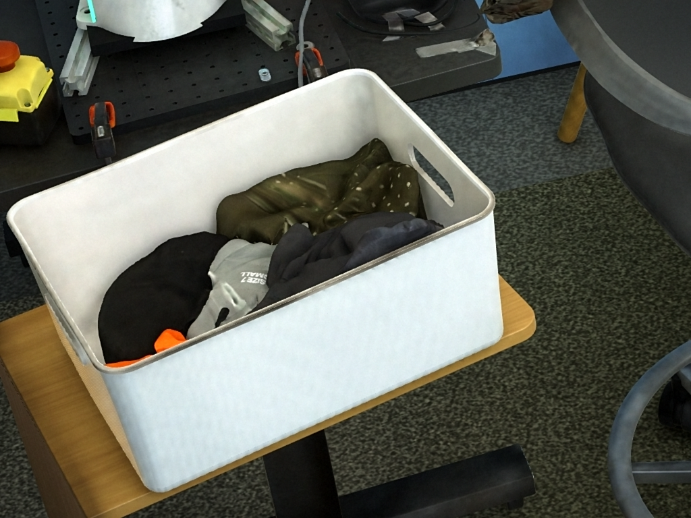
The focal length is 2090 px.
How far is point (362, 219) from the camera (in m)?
1.936
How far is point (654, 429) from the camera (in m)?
2.805
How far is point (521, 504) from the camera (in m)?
2.682
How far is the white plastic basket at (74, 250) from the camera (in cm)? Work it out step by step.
Real size ≈ 40.0 cm
Opposite edges: (69, 356), (474, 174)
Apparent size = √((474 − 69)² + (356 − 174)²) = 444 px
Distance from the camera = focal length × real size ÷ apparent size = 2090 × 40.0 ÷ 444 = 188.3 cm
